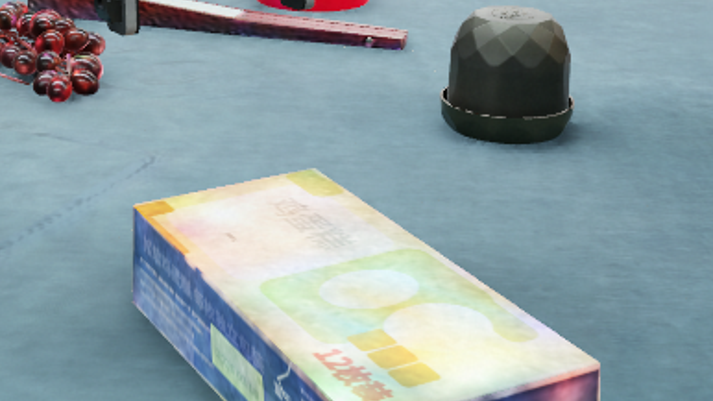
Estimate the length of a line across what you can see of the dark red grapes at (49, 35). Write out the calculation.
True size ~ 4.7 cm
Edges: (31, 73), (60, 15)
Size in pixels = sqrt((60 - 31)**2 + (73 - 15)**2) = 65 px
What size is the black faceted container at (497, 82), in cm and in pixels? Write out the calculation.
True size ~ 7.2 cm
Edges: (451, 58), (570, 65)
Size in pixels = sqrt((570 - 451)**2 + (65 - 58)**2) = 119 px
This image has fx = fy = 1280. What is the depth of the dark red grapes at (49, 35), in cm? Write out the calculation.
Distance from the camera = focal length * true size / size in pixels = 1280 * 4.7 / 65 = 92.6 cm
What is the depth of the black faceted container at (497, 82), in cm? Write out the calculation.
Distance from the camera = focal length * true size / size in pixels = 1280 * 7.2 / 119 = 77.4 cm
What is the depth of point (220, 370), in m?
0.495
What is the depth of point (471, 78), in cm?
78.1
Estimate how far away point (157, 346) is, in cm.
54.2
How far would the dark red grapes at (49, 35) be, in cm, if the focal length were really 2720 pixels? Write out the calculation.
Distance from the camera = focal length * true size / size in pixels = 2720 * 4.7 / 65 = 196.7 cm
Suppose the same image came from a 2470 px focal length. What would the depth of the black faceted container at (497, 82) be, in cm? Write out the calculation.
Distance from the camera = focal length * true size / size in pixels = 2470 * 7.2 / 119 = 149.4 cm
